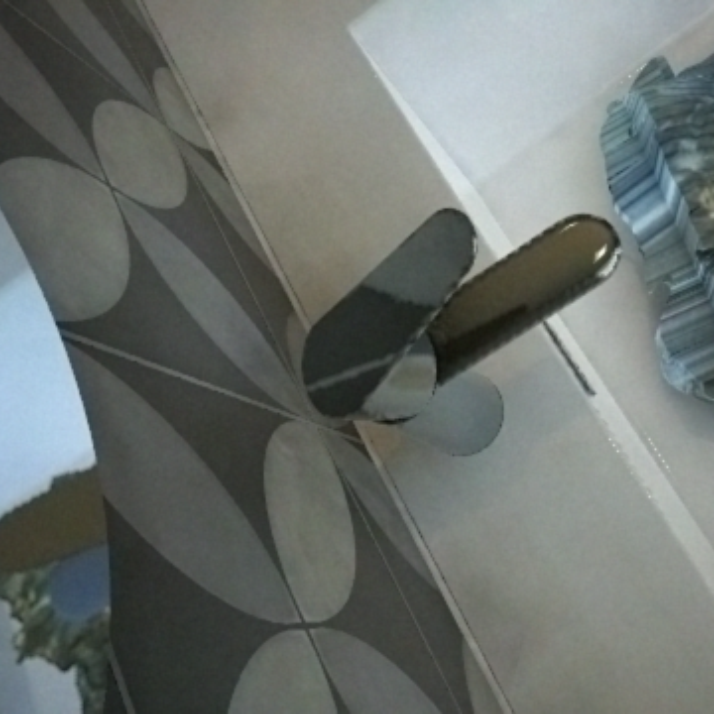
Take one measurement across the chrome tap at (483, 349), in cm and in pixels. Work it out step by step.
True size ≈ 13.4 cm
Edges: (418, 441), (581, 214)
Size in the image = √((581 − 418)² + (441 − 214)²) = 279 px
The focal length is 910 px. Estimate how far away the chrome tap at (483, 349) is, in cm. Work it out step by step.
Distance from the camera = focal length × true size ÷ size in the image = 910 × 13.4 ÷ 279 = 43.7 cm
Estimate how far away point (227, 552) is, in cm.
31.8
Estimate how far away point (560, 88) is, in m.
0.662
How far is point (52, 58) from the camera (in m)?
0.459
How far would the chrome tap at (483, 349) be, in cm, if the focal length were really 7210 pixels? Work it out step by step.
Distance from the camera = focal length × true size ÷ size in the image = 7210 × 13.4 ÷ 279 = 346.3 cm
